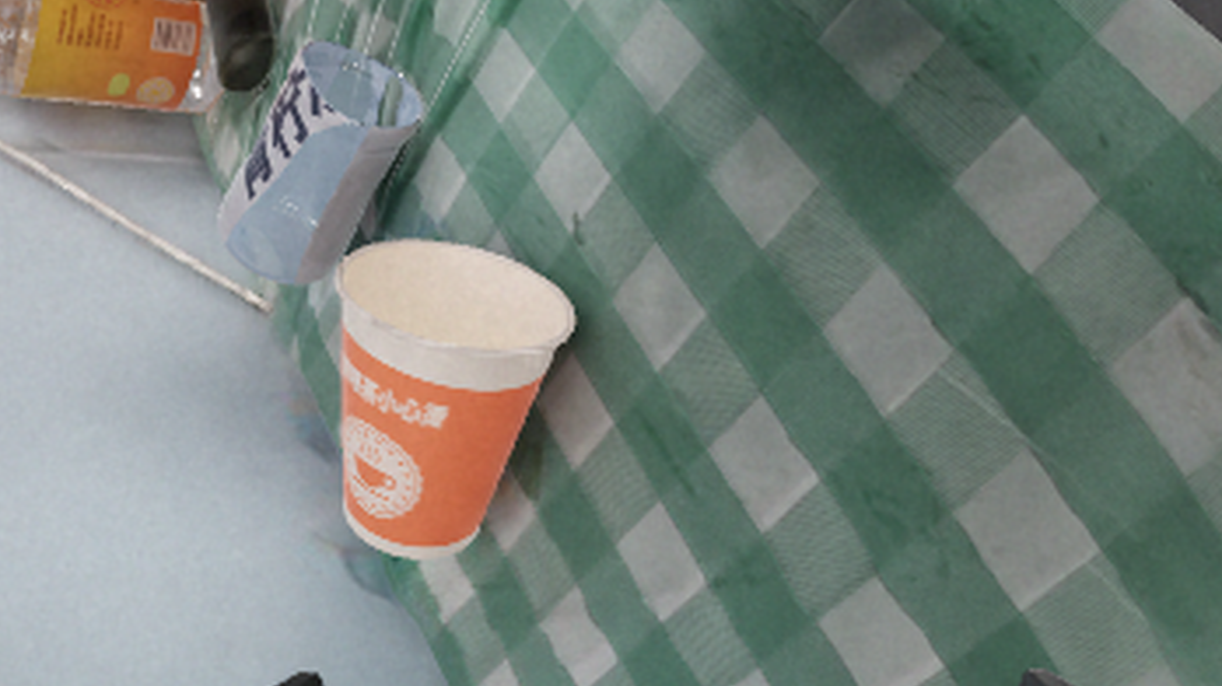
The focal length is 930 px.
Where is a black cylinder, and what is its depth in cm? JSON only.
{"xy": [250, 33], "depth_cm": 49.6}
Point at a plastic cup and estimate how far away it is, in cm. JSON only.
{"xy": [323, 204], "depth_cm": 40.8}
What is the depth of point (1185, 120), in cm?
21.2
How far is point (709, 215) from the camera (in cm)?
31.7
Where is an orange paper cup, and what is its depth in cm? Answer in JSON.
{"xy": [428, 474], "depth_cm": 34.1}
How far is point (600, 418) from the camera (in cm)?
35.8
